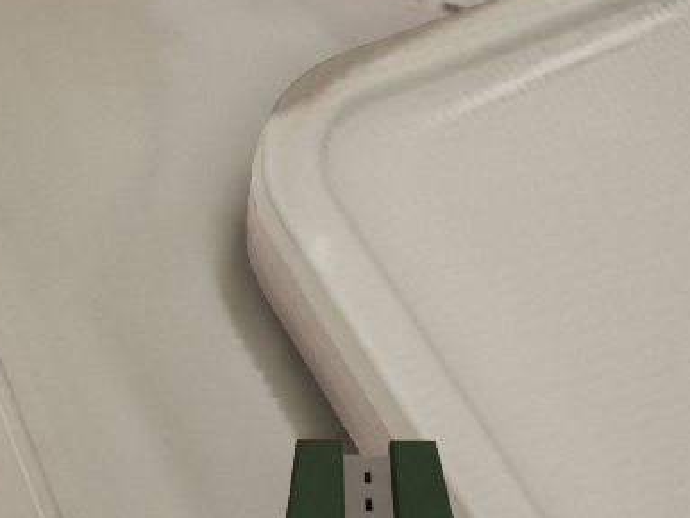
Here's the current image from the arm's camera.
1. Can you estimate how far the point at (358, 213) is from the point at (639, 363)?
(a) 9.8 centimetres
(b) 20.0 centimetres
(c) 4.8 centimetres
(c) 4.8 centimetres
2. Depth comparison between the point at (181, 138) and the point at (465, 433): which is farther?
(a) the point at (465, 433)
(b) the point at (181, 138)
(b) the point at (181, 138)
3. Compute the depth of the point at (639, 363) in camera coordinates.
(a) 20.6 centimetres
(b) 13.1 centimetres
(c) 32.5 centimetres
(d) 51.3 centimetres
(a) 20.6 centimetres
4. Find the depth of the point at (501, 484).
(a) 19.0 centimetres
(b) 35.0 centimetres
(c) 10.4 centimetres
(a) 19.0 centimetres
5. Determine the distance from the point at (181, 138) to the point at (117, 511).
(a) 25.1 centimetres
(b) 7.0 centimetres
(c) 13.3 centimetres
(b) 7.0 centimetres
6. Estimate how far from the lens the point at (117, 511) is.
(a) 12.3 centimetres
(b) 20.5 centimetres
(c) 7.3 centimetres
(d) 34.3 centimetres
(b) 20.5 centimetres
